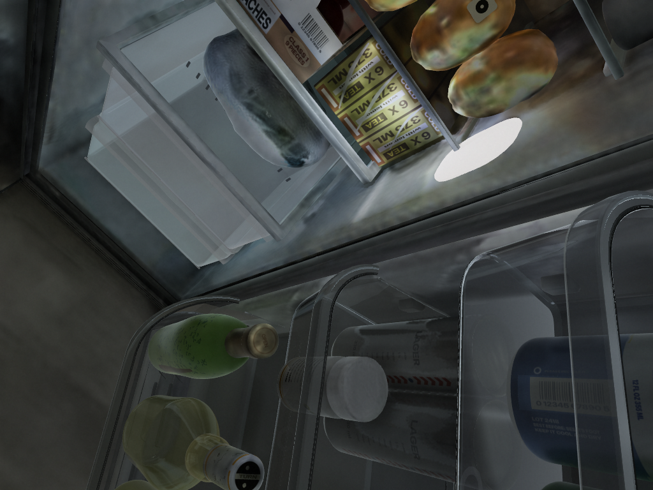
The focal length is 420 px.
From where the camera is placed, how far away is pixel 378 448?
30.8cm

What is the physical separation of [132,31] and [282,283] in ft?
1.566

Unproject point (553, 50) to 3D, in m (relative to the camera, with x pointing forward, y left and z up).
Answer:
(0.424, -0.232, 0.198)

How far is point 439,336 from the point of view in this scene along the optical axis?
0.945ft

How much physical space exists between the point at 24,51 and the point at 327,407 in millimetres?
636

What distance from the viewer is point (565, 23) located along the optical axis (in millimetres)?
619

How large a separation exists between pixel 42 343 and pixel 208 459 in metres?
0.879

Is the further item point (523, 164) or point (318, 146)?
point (318, 146)

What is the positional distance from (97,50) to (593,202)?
0.709 meters

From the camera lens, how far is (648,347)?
0.606 feet

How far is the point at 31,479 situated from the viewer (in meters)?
0.921

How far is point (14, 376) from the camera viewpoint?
0.941 m

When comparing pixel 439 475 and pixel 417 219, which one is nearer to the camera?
pixel 439 475

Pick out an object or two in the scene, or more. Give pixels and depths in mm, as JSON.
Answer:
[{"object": "pale yellow-green bottle", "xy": [155, 426], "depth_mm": 400}, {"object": "green bottle", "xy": [178, 352], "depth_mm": 421}]

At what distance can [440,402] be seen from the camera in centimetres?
28.2

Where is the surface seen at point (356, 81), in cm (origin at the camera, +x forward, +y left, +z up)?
(58.8, -4.3, 23.1)

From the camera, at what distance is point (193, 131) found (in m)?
0.683

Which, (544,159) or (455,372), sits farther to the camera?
(544,159)
